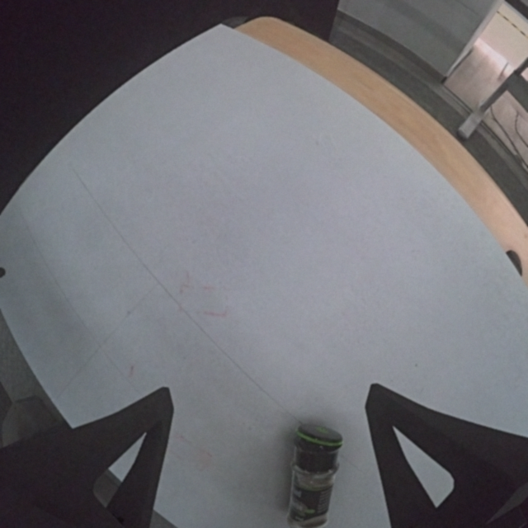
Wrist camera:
### In the photo, does the spice jar appear to the left of the hand?
No.

### In the photo, does the point at (x=324, y=467) appear to the left of the hand?
No.

### In the photo, does the point at (x=333, y=459) appear to the left of the hand?
No.

### In the photo, does the point at (x=321, y=464) appear to the left of the hand?
No.

### how far till the fingertips are even with the point at (x=333, y=459)
In cm, please. Roughly is fine. Leave out the unit.
5

### Along the gripper's forward direction, how far do the fingertips have left to the point at (x=324, y=467), in cm? Roughly is fine. Leave out the unit.
4

